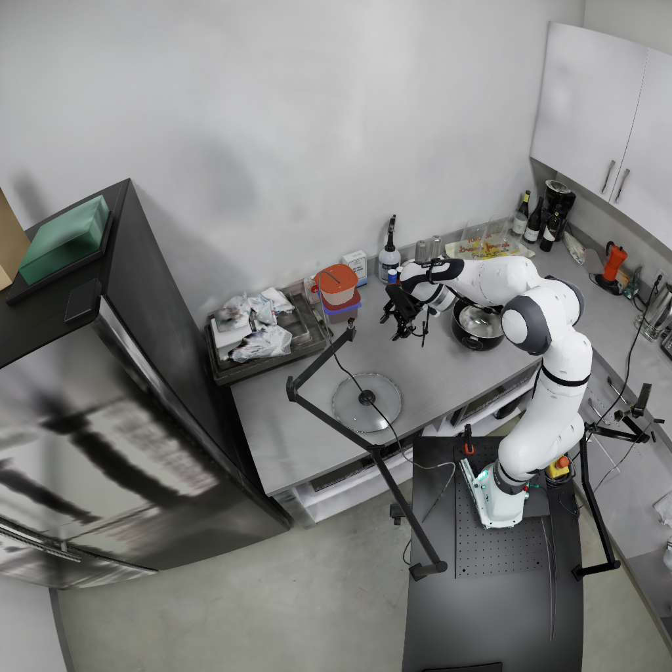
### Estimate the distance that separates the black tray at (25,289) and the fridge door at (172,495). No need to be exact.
71 cm

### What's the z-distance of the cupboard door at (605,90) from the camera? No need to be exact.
92 cm

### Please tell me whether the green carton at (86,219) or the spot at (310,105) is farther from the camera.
the spot at (310,105)

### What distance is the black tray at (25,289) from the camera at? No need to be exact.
54 cm

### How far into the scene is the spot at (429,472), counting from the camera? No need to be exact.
107 cm

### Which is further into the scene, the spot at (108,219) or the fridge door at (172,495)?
the fridge door at (172,495)

